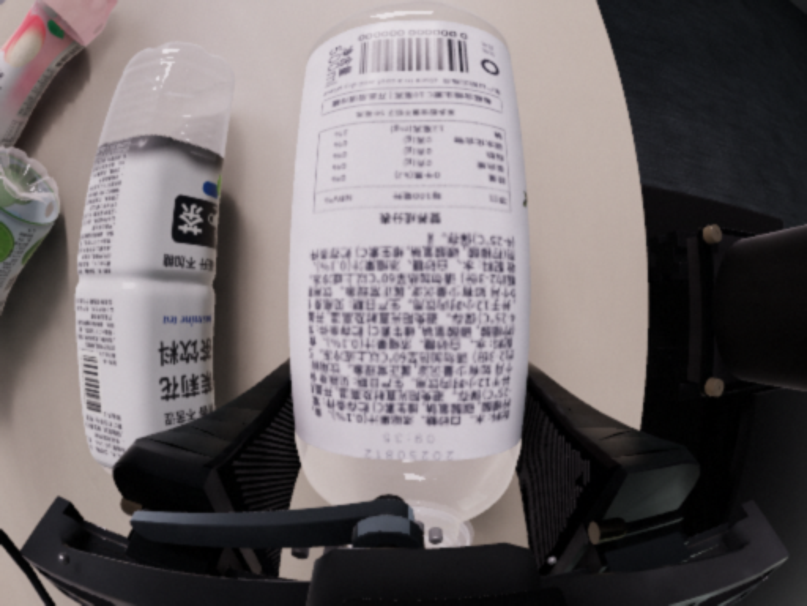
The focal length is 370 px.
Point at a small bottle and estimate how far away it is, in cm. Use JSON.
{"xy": [429, 366], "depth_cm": 7.7}
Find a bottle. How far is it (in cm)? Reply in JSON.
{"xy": [131, 177], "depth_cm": 10.3}
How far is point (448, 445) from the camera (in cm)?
7.7
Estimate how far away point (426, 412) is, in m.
0.08
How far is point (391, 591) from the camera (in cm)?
2.4
